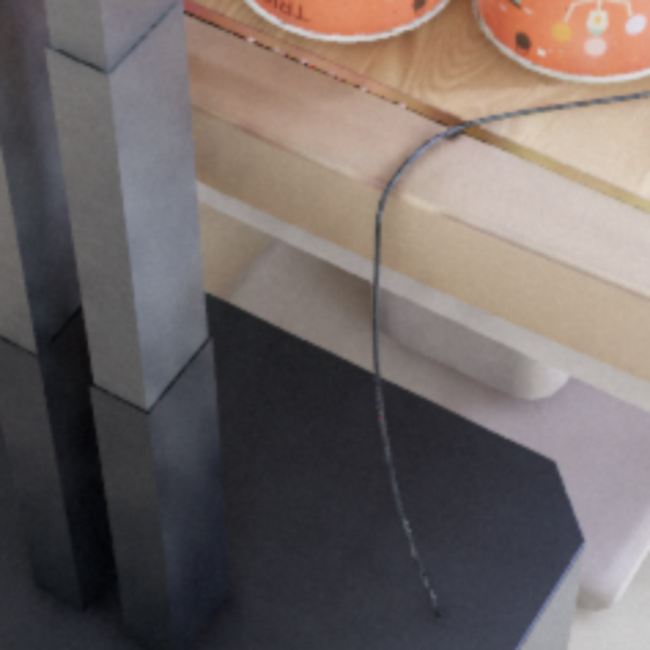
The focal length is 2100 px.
Prompt: How far off is the surface at (533, 385) from whoever took this picture?
Response: Around 6.9 ft.

Prompt: How far apart are the surface at (533, 385) and the surface at (407, 346) in real space, point to point?
Response: Just about 0.5 ft.

Prompt: Depth of the surface at (300, 234) from the viewer?
Response: I'd say 5.2 ft.

Prompt: Verify: the surface at (229, 368) has smaller depth from the camera than the surface at (6, 220). Reply YES or NO.
Response: NO

Prompt: Which one is deeper in the image, the surface at (596, 393) or the surface at (489, 580)?
Response: The surface at (596, 393) is further away.

Prompt: how far away is the surface at (407, 346) from the camera in this shot
Response: It's about 7.2 ft away.

Prompt: How much is the distance from the surface at (6, 220) to the surface at (300, 234)?
Response: It's about 0.9 ft.

